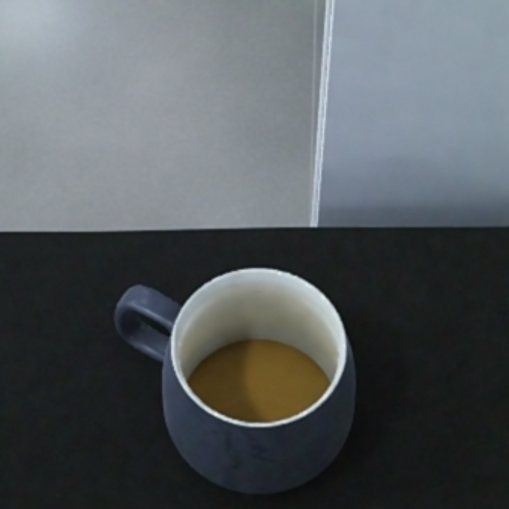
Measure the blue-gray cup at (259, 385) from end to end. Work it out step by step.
True span ~ 10.5 cm
Opposite edges: (207, 282), (307, 481)
Span in pixels = sqrt((307 - 207)**2 + (481 - 282)**2) = 223 px
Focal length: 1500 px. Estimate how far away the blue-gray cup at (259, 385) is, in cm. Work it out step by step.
Distance = focal length * true span / span in pixels = 1500 * 10.5 / 223 = 70.6 cm
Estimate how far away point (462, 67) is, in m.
0.721
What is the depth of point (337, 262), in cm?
78.5
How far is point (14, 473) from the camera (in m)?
0.746
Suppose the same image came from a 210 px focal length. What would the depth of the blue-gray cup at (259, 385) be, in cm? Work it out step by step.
Distance = focal length * true span / span in pixels = 210 * 10.5 / 223 = 9.9 cm
